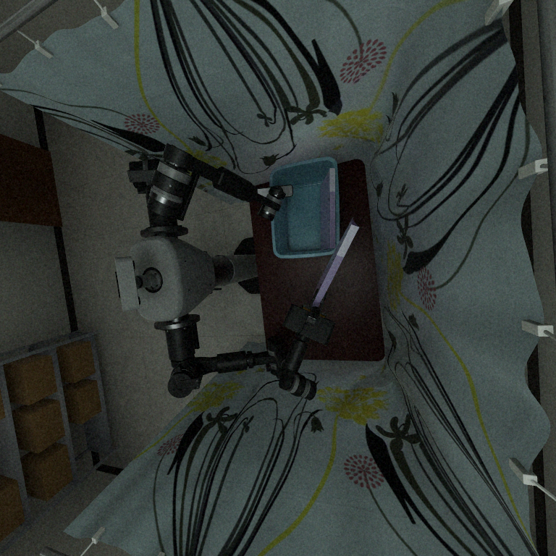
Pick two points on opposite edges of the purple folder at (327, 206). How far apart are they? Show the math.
Real size: about 32.0 cm
Edge pixels: (327, 173), (327, 249)
Apparent size = 249 - 173 = 76 px
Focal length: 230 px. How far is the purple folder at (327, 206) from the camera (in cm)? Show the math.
Distance = focal length * real size / apparent size = 230 * 32.0 / 76 = 96.8 cm
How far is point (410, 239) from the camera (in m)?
0.586
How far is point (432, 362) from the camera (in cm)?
51.0
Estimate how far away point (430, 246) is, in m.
0.467
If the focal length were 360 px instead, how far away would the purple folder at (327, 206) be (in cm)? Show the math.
Distance = focal length * real size / apparent size = 360 * 32.0 / 76 = 151.6 cm
